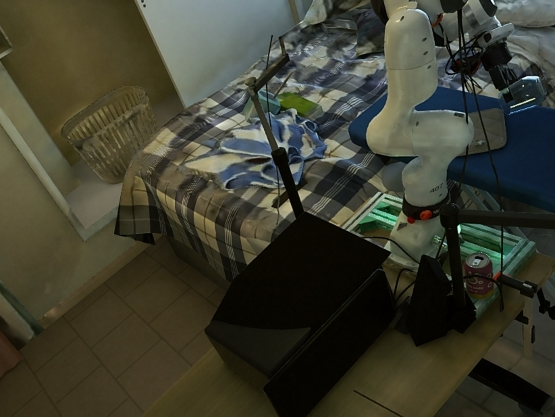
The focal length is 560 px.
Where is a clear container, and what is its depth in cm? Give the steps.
Position in the image: (526, 92)
Endpoints: (515, 82), (529, 108)
Apparent size = sqrt((529 - 515)^2 + (108 - 82)^2) = 30 px
Physical size ≈ 8.3 cm
Distance from the camera = focal length * physical size / apparent size = 560 * 8.3 / 30 = 154.9 cm
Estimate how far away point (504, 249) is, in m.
1.475
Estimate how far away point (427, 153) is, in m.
1.358
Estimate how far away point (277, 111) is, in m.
2.496
